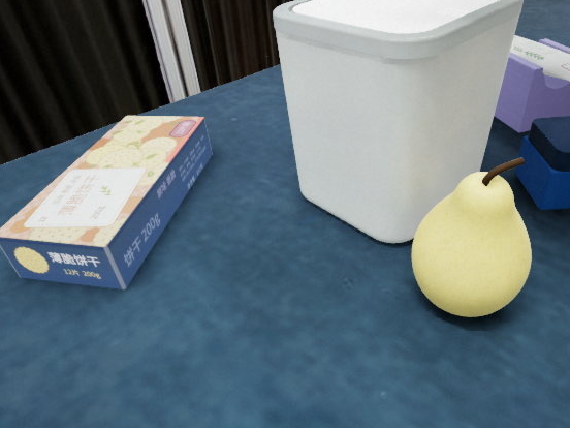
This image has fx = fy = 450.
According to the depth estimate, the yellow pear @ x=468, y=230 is 257 millimetres from the camera.
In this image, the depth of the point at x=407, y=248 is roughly 363 millimetres.
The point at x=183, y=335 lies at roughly 317 millimetres from the camera.
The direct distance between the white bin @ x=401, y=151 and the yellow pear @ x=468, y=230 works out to 76 millimetres.
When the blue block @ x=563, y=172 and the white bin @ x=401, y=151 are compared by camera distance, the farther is the blue block.
